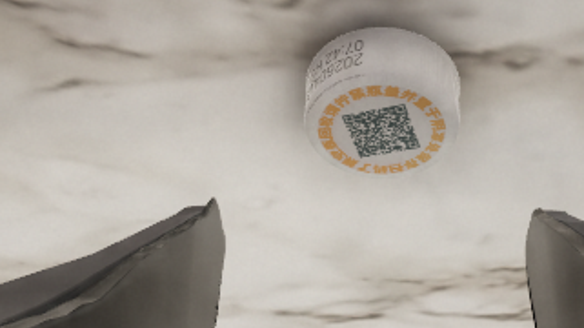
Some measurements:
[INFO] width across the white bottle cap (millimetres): 28
